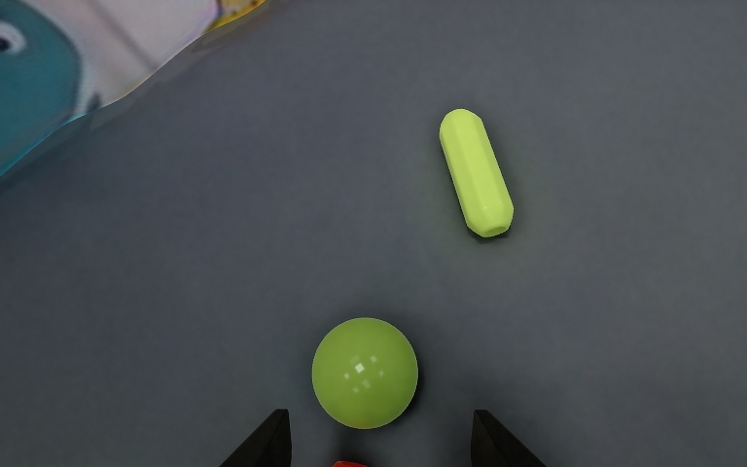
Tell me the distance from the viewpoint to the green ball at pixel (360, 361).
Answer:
Approx. 131 mm.
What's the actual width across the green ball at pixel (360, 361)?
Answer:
Approx. 34 mm.
